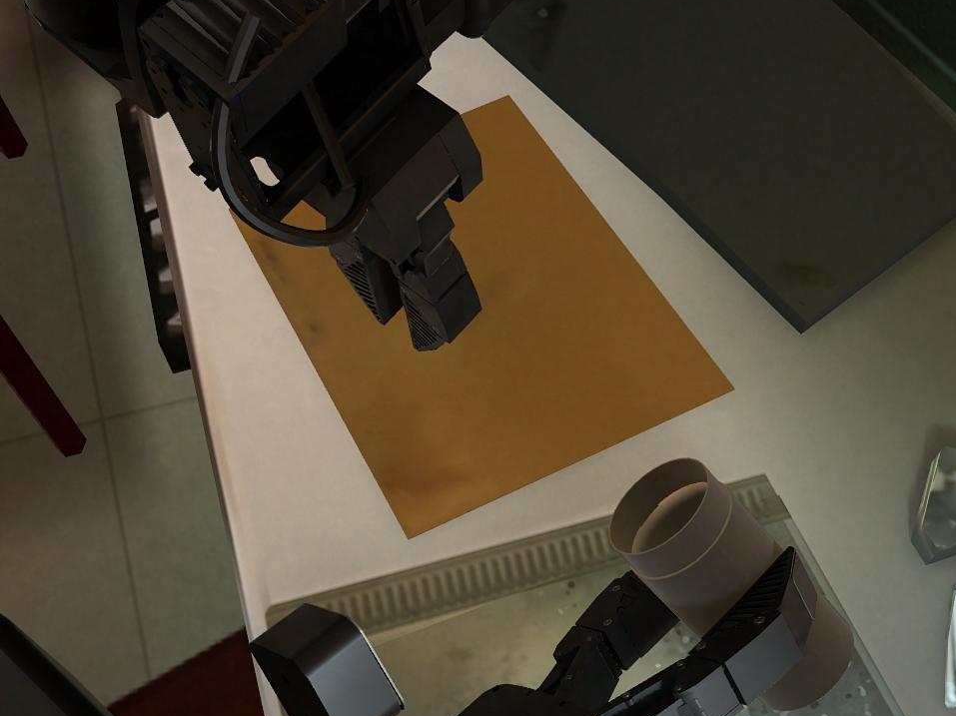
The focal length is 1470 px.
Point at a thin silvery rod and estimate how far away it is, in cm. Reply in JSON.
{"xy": [952, 648], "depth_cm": 79.0}
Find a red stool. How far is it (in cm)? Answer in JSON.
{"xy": [27, 374], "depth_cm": 138.7}
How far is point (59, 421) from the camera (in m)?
1.483
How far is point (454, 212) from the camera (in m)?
0.873
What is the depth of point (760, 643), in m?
0.630
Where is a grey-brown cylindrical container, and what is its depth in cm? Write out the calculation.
Location: (667, 509)
Endpoints: (645, 584), (734, 495)
Span in the image = √((734 − 645)² + (584 − 495)²) = 126 px
Actual span ≈ 5.7 cm
Distance = focal length × actual span ÷ span in the image = 1470 × 5.7 ÷ 126 = 66.5 cm
